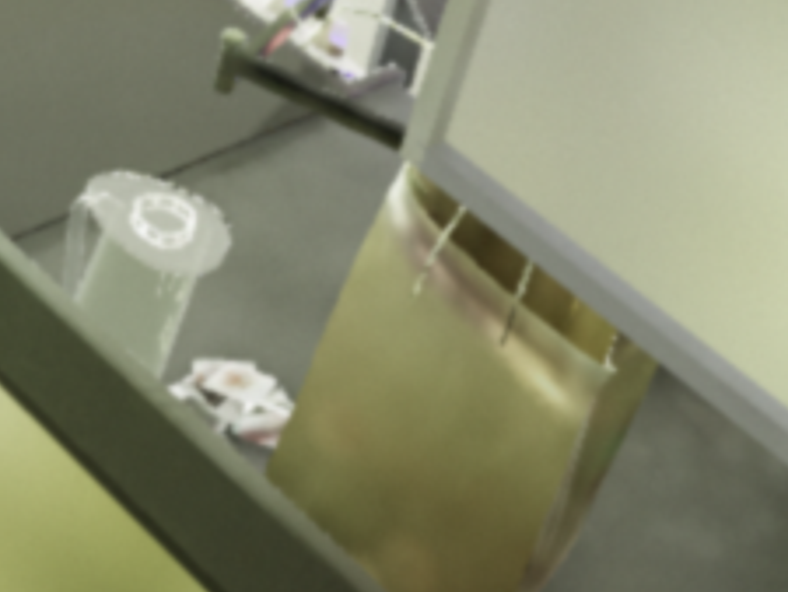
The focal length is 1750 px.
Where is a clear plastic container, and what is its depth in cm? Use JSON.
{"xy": [148, 260], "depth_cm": 140.4}
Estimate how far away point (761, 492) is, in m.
1.634
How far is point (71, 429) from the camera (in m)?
1.472
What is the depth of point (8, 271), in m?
1.465
